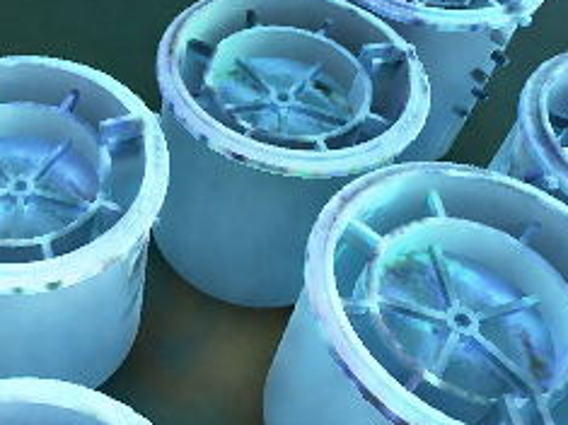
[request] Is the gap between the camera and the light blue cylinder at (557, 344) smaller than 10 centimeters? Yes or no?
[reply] No
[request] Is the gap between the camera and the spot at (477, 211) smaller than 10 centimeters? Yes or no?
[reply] No
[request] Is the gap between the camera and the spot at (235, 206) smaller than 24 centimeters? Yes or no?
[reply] Yes
